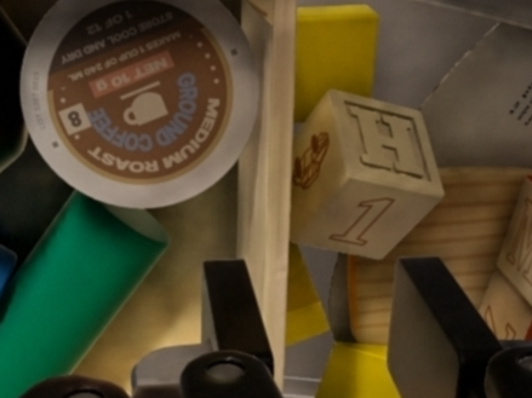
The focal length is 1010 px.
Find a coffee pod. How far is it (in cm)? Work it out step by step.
Position in the image: (193, 88)
Opposite edges: (22, 103), (259, 103)
Apparent size = 259 − 22 = 237 px
Actual size ≈ 5.1 cm
Depth = focal length × actual size ÷ apparent size = 1010 × 5.1 ÷ 237 = 21.7 cm
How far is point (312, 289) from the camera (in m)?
0.292
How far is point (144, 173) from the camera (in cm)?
22.1
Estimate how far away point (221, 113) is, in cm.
21.6
